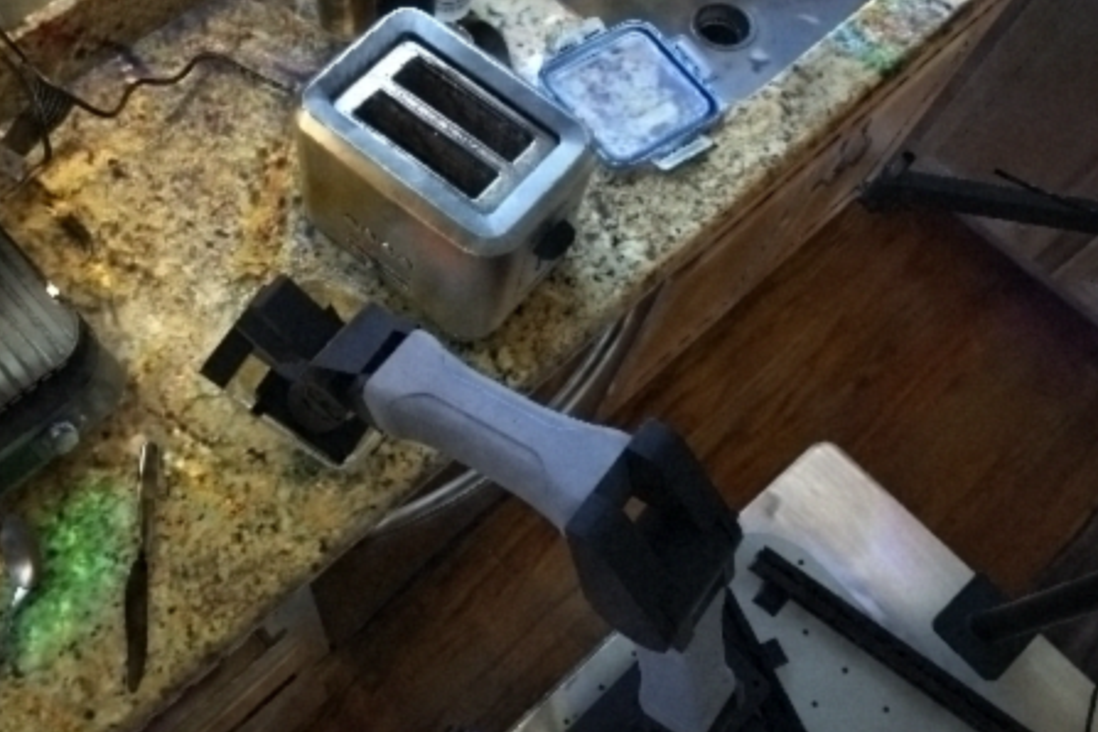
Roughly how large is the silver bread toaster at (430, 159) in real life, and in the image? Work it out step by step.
Physical size ≈ 28.8 cm
Endpoints: (317, 71), (560, 261)
Size in the image = √((560 - 317)² + (261 - 71)²) = 308 px
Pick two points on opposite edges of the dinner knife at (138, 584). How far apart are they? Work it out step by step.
Physical size ≈ 23.7 cm
Endpoints: (131, 695), (148, 440)
Size in the image = √((148 - 131)² + (695 - 440)²) = 256 px
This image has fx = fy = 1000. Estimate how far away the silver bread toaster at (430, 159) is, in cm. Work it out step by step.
Distance = focal length × physical size / size in the image = 1000 × 28.8 / 308 = 93.5 cm
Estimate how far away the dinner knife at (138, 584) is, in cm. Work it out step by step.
Distance = focal length × physical size / size in the image = 1000 × 23.7 / 256 = 92.6 cm
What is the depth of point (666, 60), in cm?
120.3
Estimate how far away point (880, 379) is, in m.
2.05
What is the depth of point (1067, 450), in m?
2.00
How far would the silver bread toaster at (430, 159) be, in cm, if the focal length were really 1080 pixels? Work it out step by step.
Distance = focal length × physical size / size in the image = 1080 × 28.8 / 308 = 101.0 cm
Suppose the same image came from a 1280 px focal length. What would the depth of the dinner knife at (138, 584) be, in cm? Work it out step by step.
Distance = focal length × physical size / size in the image = 1280 × 23.7 / 256 = 118.5 cm
